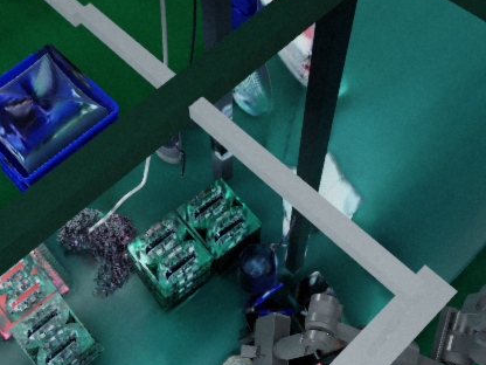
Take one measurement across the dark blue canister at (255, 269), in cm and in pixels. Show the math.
Physical size ~ 10.0 cm
Edge pixels: (238, 268), (276, 271)
Apparent size = sqrt((276 - 238)**2 + (271 - 268)**2) = 38 px
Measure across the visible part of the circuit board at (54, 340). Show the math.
Physical size ~ 17.0 cm
Edge pixels: (32, 311), (70, 362)
Apparent size = sqrt((70 - 32)**2 + (362 - 311)**2) = 64 px
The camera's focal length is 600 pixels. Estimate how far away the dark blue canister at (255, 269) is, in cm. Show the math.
Depth = focal length * physical size / apparent size = 600 * 10.0 / 38 = 157.9 cm
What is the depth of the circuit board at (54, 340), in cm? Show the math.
Depth = focal length * physical size / apparent size = 600 * 17.0 / 64 = 159.4 cm
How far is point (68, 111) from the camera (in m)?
2.15
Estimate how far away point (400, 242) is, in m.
1.71
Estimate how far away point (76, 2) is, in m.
0.74
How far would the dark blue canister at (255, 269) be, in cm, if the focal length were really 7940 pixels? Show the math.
Depth = focal length * physical size / apparent size = 7940 * 10.0 / 38 = 2089.5 cm
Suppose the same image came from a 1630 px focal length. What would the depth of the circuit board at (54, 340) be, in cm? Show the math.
Depth = focal length * physical size / apparent size = 1630 * 17.0 / 64 = 433.0 cm
